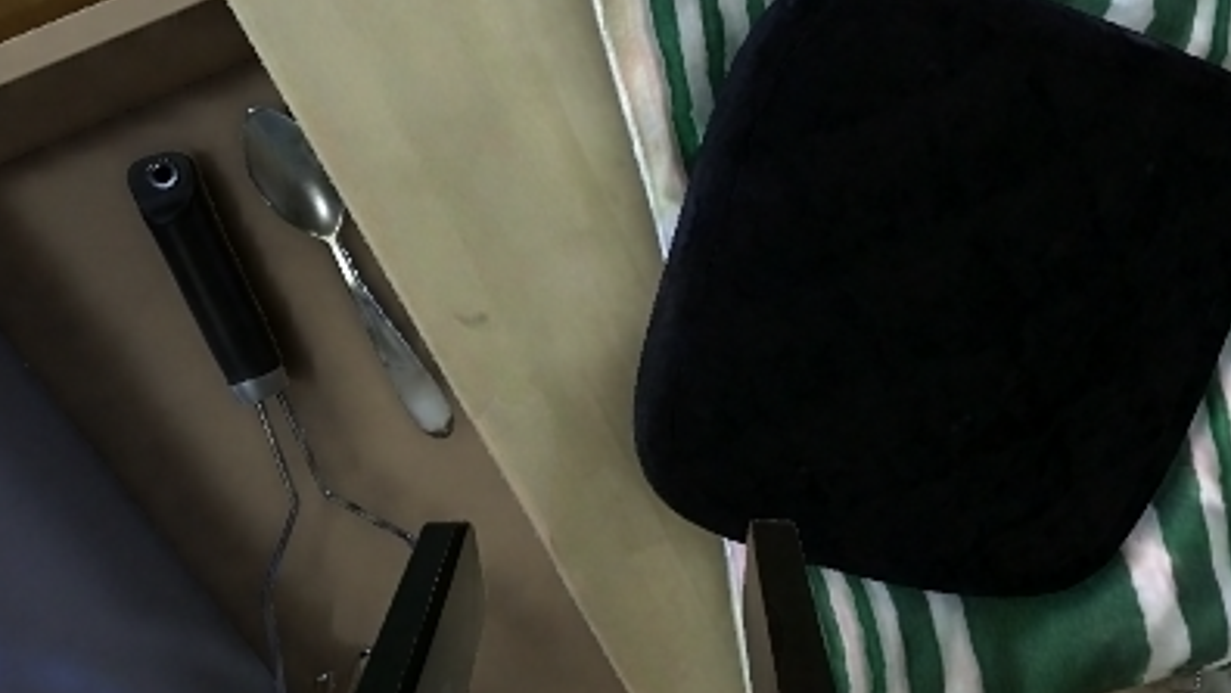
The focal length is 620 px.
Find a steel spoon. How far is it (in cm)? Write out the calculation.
Pixel: (278, 175)
Opposite edges: (250, 109), (440, 438)
Size in pixels = √((440 − 250)² + (438 − 109)²) = 380 px
Actual size ≈ 19.8 cm
Depth = focal length × actual size / size in pixels = 620 × 19.8 / 380 = 32.3 cm
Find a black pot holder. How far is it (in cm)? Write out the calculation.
Pixel: (940, 408)
Opposite edges: (869, 577), (1049, 0)
Size in pixels = √((1049 − 869)² + (577 − 0)²) = 604 px
Actual size ≈ 15.7 cm
Depth = focal length × actual size / size in pixels = 620 × 15.7 / 604 = 16.1 cm
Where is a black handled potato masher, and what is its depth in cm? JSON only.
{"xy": [231, 302], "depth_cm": 30.4}
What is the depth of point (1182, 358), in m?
0.175
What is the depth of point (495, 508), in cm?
38.0
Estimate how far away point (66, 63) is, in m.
0.219
